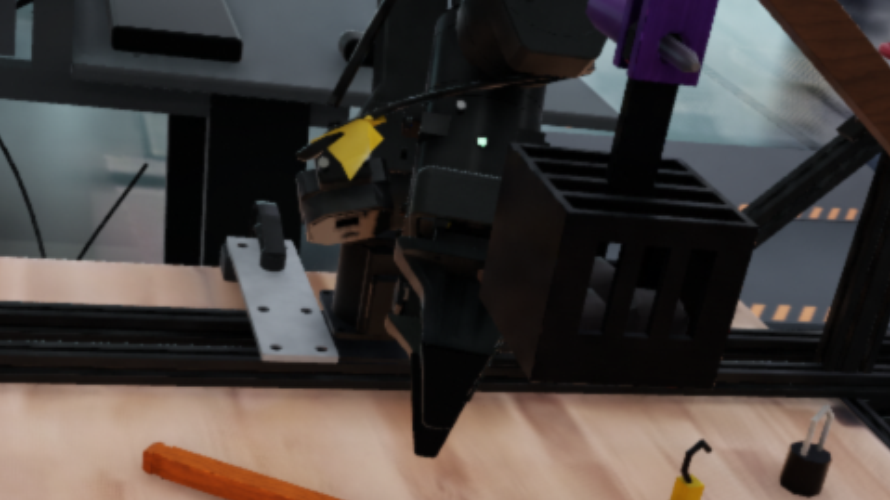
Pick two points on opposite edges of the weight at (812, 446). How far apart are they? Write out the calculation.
True span ~ 6.1 cm
Edge pixels: (797, 494), (826, 405)
Apparent span = sqrt((826 - 797)**2 + (494 - 405)**2) = 94 px
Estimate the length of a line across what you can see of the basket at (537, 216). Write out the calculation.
True span ~ 7.9 cm
Edge pixels: (496, 207), (746, 267)
Apparent span = sqrt((746 - 496)**2 + (267 - 207)**2) = 257 px
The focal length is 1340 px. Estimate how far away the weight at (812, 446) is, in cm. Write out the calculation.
Distance from the camera = focal length * true span / apparent span = 1340 * 6.1 / 94 = 87.0 cm
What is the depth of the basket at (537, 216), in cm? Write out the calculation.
Distance from the camera = focal length * true span / apparent span = 1340 * 7.9 / 257 = 41.2 cm
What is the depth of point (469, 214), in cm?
53.2
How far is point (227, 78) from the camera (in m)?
1.416
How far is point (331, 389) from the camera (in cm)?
87.8
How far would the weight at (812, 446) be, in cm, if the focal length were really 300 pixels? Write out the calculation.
Distance from the camera = focal length * true span / apparent span = 300 * 6.1 / 94 = 19.5 cm
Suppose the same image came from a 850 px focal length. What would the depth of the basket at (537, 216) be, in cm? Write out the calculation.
Distance from the camera = focal length * true span / apparent span = 850 * 7.9 / 257 = 26.1 cm
